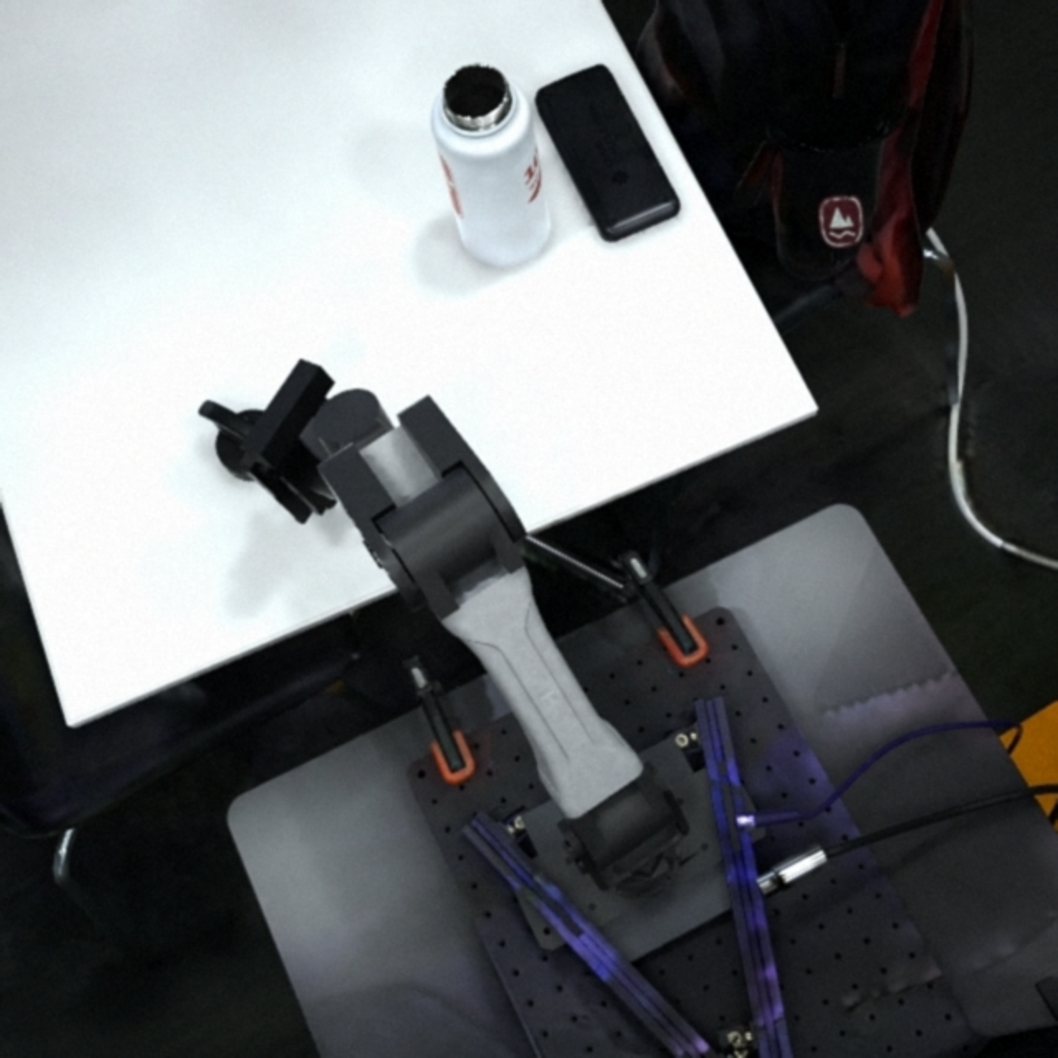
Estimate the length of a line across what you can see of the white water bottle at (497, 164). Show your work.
Actual size ≈ 8.8 cm
Edges: (444, 175), (538, 156)
Size in the image = √((538 - 444)² + (175 - 156)²) = 96 px
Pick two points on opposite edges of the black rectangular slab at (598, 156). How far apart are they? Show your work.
Actual size ≈ 8.7 cm
Edges: (568, 172), (644, 133)
Size in the image = √((644 - 568)² + (172 - 133)²) = 85 px
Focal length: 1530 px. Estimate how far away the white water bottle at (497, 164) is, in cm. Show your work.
Distance from the camera = focal length × actual size / size in the image = 1530 × 8.8 / 96 = 140.3 cm
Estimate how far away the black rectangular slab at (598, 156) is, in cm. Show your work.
Distance from the camera = focal length × actual size / size in the image = 1530 × 8.7 / 85 = 156.6 cm
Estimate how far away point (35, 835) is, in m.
1.618
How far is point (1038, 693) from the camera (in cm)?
206.1
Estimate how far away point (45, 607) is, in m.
1.463
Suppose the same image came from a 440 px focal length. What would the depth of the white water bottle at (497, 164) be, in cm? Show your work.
Distance from the camera = focal length × actual size / size in the image = 440 × 8.8 / 96 = 40.3 cm
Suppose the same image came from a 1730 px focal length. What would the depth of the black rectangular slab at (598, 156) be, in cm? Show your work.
Distance from the camera = focal length × actual size / size in the image = 1730 × 8.7 / 85 = 177.1 cm
